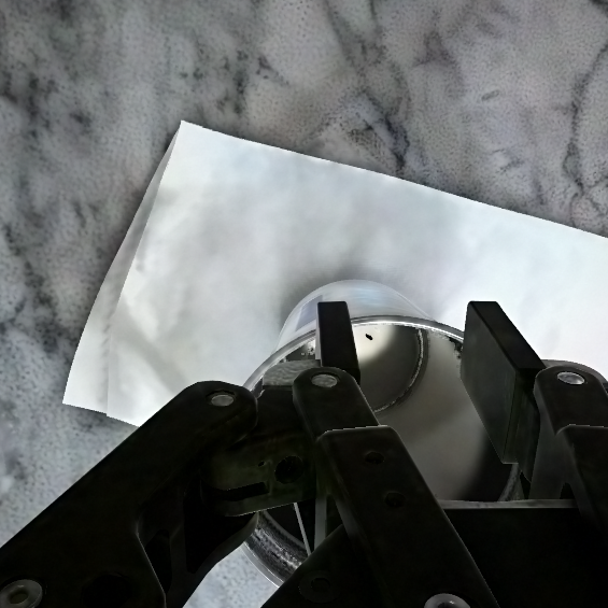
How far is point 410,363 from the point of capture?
318 mm

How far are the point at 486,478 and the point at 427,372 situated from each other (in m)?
0.080

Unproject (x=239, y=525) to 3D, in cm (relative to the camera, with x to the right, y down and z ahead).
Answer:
(-1.1, 3.9, 12.3)

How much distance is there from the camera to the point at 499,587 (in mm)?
84

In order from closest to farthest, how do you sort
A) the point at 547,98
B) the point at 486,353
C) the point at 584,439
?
the point at 584,439 < the point at 486,353 < the point at 547,98

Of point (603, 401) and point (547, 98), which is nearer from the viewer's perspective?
point (603, 401)

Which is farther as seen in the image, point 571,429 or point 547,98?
point 547,98

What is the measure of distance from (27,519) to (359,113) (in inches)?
9.74

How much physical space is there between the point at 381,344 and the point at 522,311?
2.57 inches

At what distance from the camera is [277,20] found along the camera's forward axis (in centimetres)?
28.8

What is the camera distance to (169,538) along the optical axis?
0.336 ft

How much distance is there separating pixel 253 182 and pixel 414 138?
0.236 ft

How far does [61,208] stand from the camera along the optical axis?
11.96 inches

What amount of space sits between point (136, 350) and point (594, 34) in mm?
236

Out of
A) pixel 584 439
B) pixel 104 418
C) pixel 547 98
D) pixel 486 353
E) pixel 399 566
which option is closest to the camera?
pixel 399 566

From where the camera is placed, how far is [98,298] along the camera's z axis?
12.02 inches

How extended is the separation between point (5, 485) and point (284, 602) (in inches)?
11.58

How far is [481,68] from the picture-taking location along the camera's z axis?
295mm

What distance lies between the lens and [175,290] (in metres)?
0.304

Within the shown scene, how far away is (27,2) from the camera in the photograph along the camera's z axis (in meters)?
0.284

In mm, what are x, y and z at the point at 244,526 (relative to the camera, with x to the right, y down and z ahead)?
(-10, 39, 123)

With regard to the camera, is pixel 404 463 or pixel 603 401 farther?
pixel 603 401

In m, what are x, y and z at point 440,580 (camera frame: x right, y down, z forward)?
(0.015, 0.030, 0.076)
